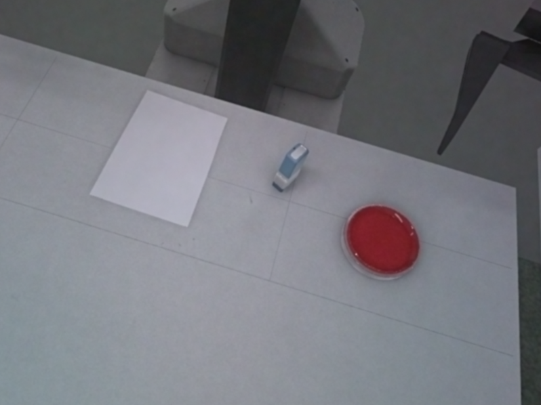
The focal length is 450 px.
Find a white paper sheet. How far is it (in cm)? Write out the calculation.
Pixel: (168, 164)
Edges: (118, 141), (207, 174)
Size in the image = sqrt((207 - 118)^2 + (174 - 141)^2) = 95 px
Actual size: about 10.2 cm
Depth = focal length * actual size / size in the image = 450 * 10.2 / 95 = 48.3 cm
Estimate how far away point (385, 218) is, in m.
0.473
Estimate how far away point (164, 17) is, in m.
1.099
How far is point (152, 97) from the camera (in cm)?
51.7
